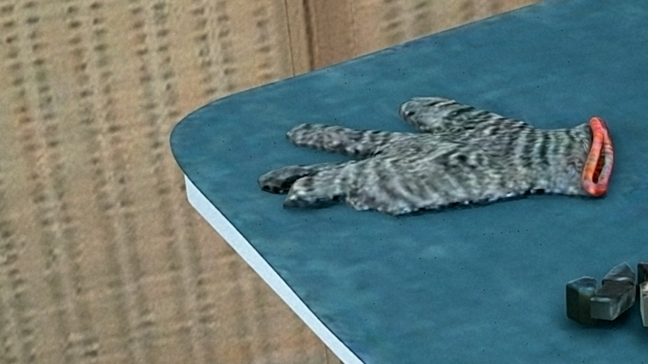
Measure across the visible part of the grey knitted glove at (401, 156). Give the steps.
True size ≈ 18.3 cm
Edge pixels: (272, 170), (609, 136)
Apparent size = √((609 - 272)² + (170 - 136)²) = 339 px
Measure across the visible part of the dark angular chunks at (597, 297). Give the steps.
True size ≈ 3.6 cm
Edge pixels: (566, 309), (635, 285)
Apparent size = √((635 - 566)² + (309 - 285)²) = 73 px
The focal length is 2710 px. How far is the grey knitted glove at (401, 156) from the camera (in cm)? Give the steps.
Depth = focal length · true size / apparent size = 2710 · 18.3 / 339 = 146.3 cm
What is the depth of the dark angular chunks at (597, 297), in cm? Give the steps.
Depth = focal length · true size / apparent size = 2710 · 3.6 / 73 = 133.6 cm
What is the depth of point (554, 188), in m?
1.437
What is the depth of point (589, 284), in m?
1.324
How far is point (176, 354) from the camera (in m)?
2.188
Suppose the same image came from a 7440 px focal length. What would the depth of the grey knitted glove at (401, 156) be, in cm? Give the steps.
Depth = focal length · true size / apparent size = 7440 · 18.3 / 339 = 401.6 cm
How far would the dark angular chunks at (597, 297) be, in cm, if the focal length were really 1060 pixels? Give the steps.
Depth = focal length · true size / apparent size = 1060 · 3.6 / 73 = 52.3 cm
